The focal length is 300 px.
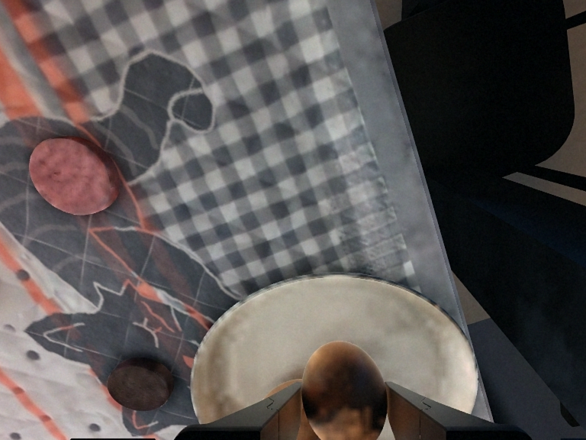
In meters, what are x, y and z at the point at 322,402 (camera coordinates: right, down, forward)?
(0.015, 0.084, 0.136)

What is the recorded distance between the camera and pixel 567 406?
0.815ft

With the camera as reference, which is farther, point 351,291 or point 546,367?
point 546,367

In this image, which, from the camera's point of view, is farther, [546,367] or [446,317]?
[546,367]

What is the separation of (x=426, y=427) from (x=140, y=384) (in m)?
0.21

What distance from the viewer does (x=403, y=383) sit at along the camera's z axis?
22.0 centimetres

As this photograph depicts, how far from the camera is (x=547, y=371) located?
0.27 meters

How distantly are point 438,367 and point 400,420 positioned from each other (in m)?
0.10

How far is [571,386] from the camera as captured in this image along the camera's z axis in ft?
0.80

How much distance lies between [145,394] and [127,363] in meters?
0.03

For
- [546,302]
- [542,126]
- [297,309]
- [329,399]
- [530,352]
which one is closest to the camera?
[329,399]

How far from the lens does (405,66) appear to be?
2.065ft

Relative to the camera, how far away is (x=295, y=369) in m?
0.23

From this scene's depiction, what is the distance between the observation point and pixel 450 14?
58.6cm

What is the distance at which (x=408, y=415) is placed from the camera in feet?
0.39

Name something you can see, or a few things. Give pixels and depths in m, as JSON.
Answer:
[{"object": "dark brown round cookie", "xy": [131, 376], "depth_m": 0.233}, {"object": "pink round cookie", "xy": [75, 167], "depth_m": 0.185}, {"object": "brown egg", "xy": [349, 405], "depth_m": 0.133}]

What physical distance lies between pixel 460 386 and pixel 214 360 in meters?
0.18

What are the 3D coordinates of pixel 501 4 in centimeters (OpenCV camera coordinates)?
(43.9, -44.9, 56.8)
